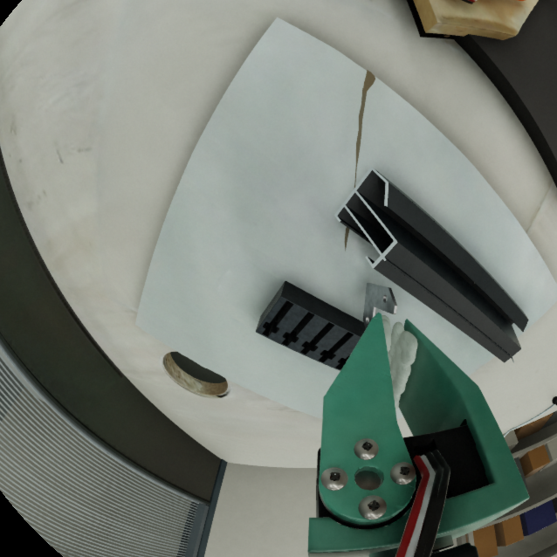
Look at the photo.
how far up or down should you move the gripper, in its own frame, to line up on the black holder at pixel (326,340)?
3.7 centimetres down
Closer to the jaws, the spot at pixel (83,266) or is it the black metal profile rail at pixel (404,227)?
the black metal profile rail at pixel (404,227)
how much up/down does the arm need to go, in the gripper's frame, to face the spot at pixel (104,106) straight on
13.0 centimetres up
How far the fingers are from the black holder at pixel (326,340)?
roughly 6.4 centimetres
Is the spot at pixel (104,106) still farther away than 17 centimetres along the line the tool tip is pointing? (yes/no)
no
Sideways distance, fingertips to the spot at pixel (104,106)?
16.4 centimetres to the left
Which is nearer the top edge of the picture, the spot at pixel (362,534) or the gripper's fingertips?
the gripper's fingertips
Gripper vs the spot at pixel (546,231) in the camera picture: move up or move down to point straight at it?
up
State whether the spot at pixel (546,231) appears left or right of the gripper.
right
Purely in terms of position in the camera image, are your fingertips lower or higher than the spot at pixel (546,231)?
lower
